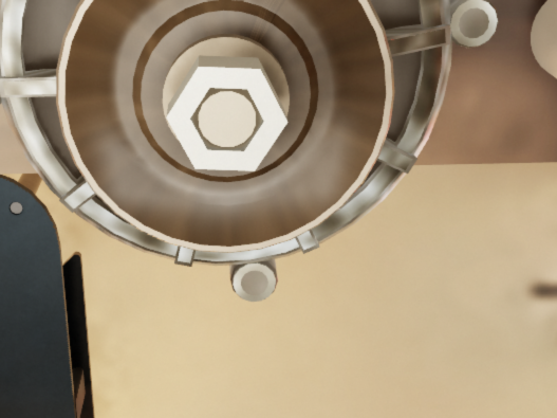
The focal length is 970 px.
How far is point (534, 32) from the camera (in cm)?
30.7
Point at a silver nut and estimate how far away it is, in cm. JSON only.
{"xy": [243, 76], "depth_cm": 19.5}
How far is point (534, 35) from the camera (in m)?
0.306
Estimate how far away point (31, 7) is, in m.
0.249
